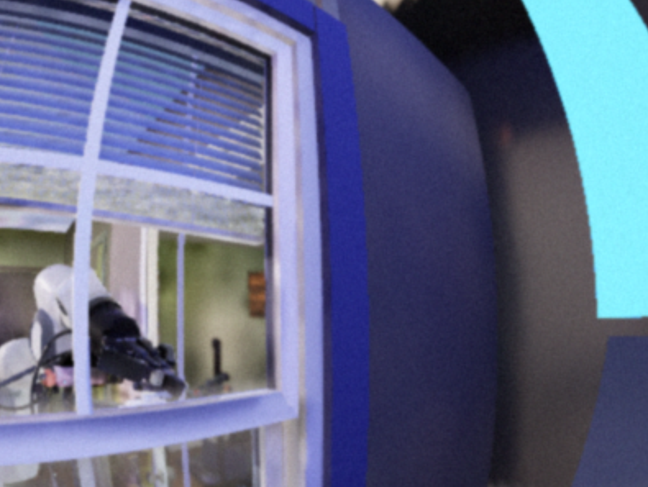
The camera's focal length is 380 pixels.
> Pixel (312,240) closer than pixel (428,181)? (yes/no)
yes
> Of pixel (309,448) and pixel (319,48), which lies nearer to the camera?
pixel (309,448)
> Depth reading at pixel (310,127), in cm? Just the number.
56.6
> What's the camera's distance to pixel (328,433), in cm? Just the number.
47.9
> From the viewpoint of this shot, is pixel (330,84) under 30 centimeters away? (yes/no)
no
